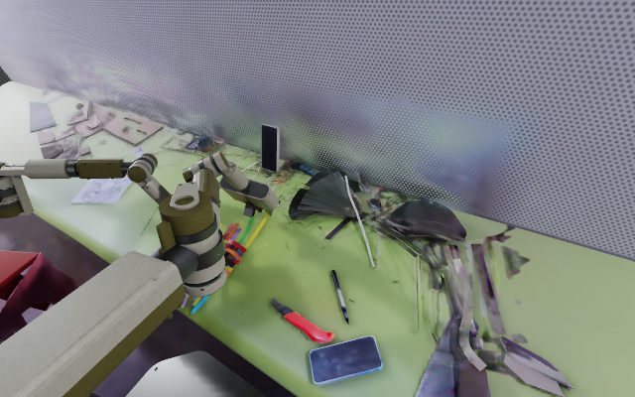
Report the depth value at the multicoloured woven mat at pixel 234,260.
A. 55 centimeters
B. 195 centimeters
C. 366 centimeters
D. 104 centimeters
D
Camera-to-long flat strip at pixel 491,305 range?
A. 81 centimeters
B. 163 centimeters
A
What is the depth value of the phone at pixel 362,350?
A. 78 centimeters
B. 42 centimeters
A
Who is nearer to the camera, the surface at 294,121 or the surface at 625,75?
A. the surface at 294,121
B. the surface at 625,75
B
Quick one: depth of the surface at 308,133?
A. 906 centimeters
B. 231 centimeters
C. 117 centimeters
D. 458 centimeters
C
